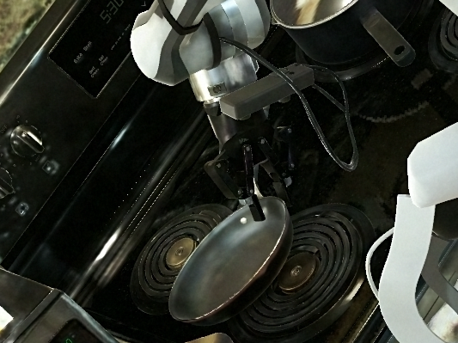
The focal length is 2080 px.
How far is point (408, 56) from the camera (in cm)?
272.9
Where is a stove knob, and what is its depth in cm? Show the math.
Pixel: (29, 143)
Opposite edges: (20, 124), (31, 156)
Span in pixels = √((31 − 20)² + (156 − 124)²) = 34 px
Physical span ≈ 4.7 cm
Distance from the camera = focal length × physical span ÷ span in pixels = 2080 × 4.7 ÷ 34 = 287.5 cm
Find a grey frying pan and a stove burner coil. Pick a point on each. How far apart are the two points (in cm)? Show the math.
Grey frying pan: at (229, 282), depth ≈ 280.5 cm
Stove burner coil: at (301, 266), depth ≈ 274.7 cm
Offset across the image ≈ 9.6 cm
Depth offset = 280.5 − 274.7 = 5.8 cm
Straight-line distance = √(offset across the image² + depth offset²) = √(9.6² + 5.8²) = 11.2 cm
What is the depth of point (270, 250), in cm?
278.0
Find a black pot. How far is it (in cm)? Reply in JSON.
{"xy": [363, 19], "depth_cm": 288.8}
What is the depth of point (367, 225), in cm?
273.0
